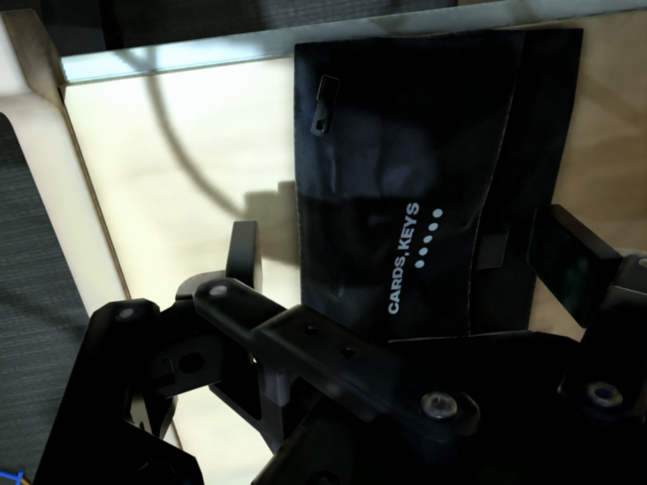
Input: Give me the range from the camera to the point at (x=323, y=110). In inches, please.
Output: Approximately 6.4 inches
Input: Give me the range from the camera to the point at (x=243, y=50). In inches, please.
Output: Approximately 7.1 inches
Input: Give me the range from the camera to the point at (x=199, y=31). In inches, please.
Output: Approximately 31.8 inches
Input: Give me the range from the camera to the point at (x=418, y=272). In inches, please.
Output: Approximately 8.2 inches
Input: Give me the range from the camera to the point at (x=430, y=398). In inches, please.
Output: Approximately 3.0 inches
